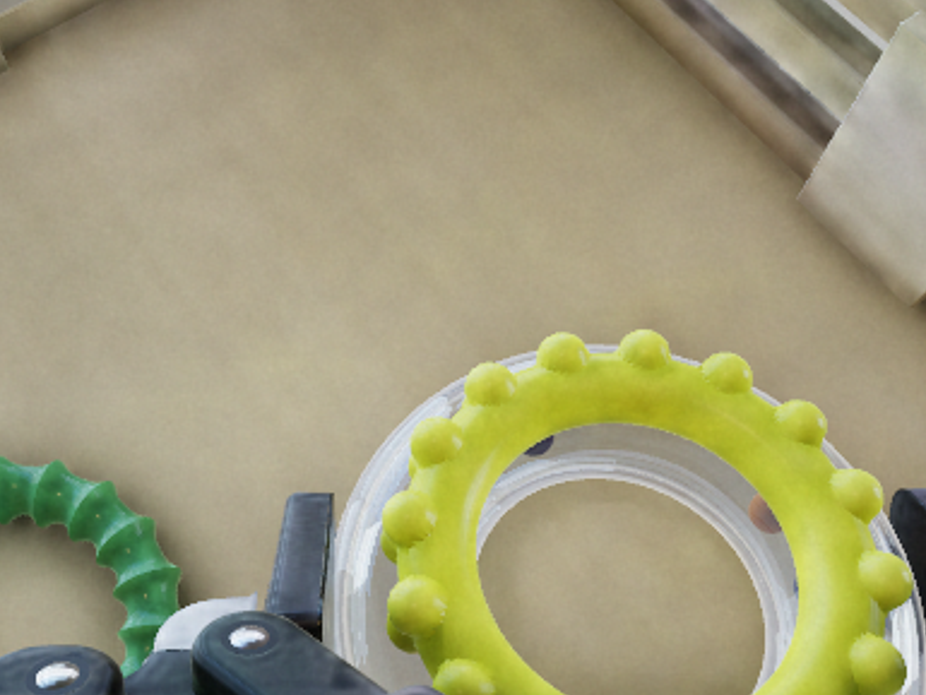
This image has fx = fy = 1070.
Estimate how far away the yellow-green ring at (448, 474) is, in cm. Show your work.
Real span ≈ 6.1 cm
Edges: (399, 577), (870, 534)
Span in the image = √((870 − 399)² + (577 − 534)²) = 473 px
Distance = focal length × real span ÷ span in the image = 1070 × 6.1 ÷ 473 = 13.8 cm
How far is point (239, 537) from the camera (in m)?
0.18
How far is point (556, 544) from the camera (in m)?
0.18
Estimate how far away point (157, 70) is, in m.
0.23
